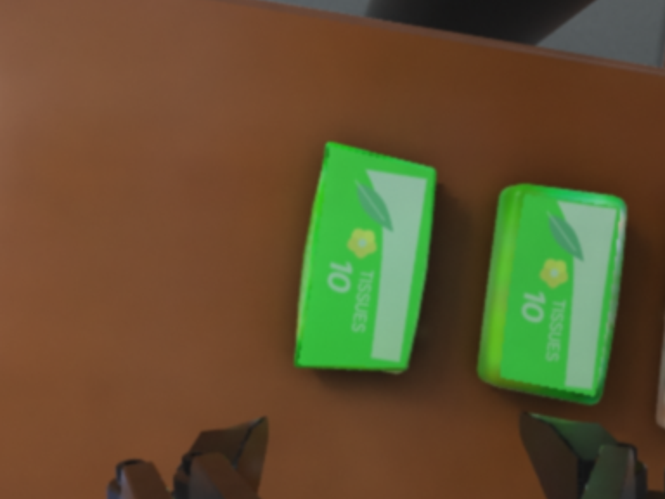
Operator: Compute the depth of the spot at pixel (456,14) in camera coordinates.
A: 6 cm B: 44 cm C: 12 cm D: 23 cm
Robot: B
Operator: Please report the distance between the lens and the spot at pixel (2,40).
A: 13 cm B: 45 cm C: 30 cm D: 20 cm
Robot: C
Operator: Is the spot at pixel (549,446) farther from the camera than the green tissue pack seen at (338,279)?
A: No B: Yes
Robot: A
Operator: Judge whether the spot at pixel (129,220) lies more than 20 cm away from the camera.
A: Yes B: No
Robot: A
Operator: Kindly provide the distance between the spot at pixel (456,14) and the green tissue pack seen at (338,279).
A: 45 cm B: 22 cm
Robot: B
Operator: Find the depth of the spot at pixel (163,290).
A: 50 cm B: 30 cm
Robot: B
Operator: Where along the depth axis is the spot at pixel (234,123), counting from the camera?
A: 117 cm B: 229 cm C: 30 cm D: 60 cm
Robot: C
